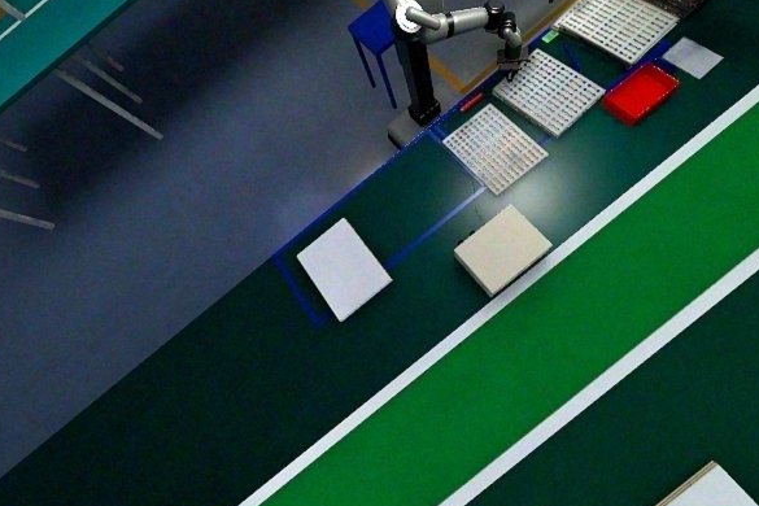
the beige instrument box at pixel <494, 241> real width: 9.6in
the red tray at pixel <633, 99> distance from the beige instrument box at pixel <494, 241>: 29.0in
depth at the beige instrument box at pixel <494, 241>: 39.3in
